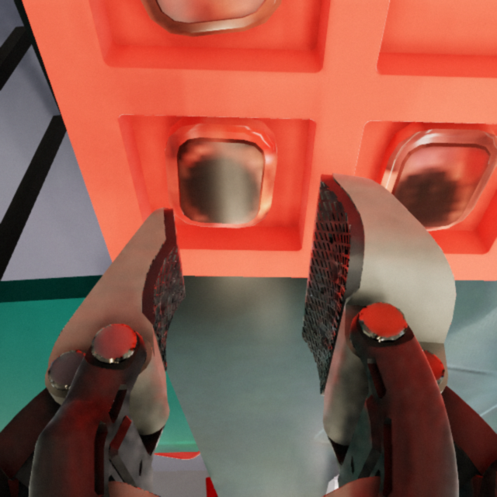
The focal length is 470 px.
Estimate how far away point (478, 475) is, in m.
0.080
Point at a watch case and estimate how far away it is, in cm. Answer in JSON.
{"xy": [227, 184], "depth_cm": 14.1}
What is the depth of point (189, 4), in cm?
10.3
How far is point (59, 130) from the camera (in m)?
0.968
